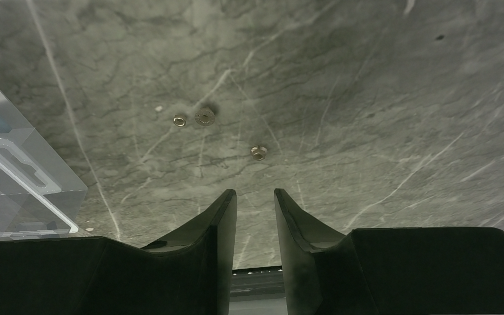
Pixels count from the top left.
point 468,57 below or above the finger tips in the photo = above
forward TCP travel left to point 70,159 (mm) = 34
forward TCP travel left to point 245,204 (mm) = 34
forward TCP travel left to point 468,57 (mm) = 38
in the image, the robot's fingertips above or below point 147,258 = above
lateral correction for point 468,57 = right
